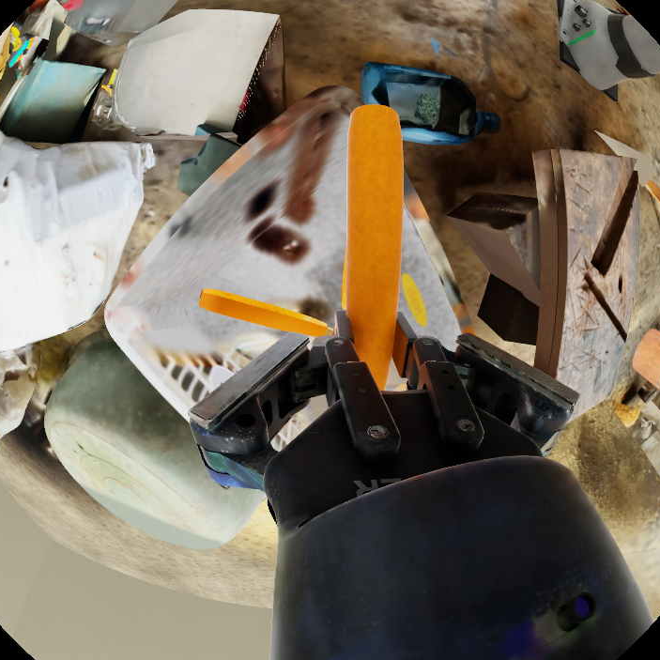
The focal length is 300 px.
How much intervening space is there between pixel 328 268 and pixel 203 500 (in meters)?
0.401

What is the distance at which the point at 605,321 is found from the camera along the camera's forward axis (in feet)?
0.818

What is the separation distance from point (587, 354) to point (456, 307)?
0.695 feet

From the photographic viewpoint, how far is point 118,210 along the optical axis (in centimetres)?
31.0

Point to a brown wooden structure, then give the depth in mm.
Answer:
(548, 243), 243 mm

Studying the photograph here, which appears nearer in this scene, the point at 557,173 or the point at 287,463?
the point at 287,463

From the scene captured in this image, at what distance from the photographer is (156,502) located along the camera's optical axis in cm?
42.5

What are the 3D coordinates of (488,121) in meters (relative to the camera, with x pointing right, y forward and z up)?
(0.228, 0.319, 0.297)

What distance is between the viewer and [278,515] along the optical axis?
0.198ft

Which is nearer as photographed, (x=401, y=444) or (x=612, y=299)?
(x=401, y=444)

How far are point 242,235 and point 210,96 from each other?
0.221 metres

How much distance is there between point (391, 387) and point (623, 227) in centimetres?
39.0

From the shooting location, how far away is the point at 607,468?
1.398 feet

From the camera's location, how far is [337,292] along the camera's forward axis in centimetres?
38.0

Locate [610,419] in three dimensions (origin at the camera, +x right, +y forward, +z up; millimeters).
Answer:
(669, 478, -211)

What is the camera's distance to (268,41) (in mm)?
265

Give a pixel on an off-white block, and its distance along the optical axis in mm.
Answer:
(168, 87), 280 mm

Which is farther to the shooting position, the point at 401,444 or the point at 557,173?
the point at 557,173

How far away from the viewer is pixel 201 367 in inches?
12.89
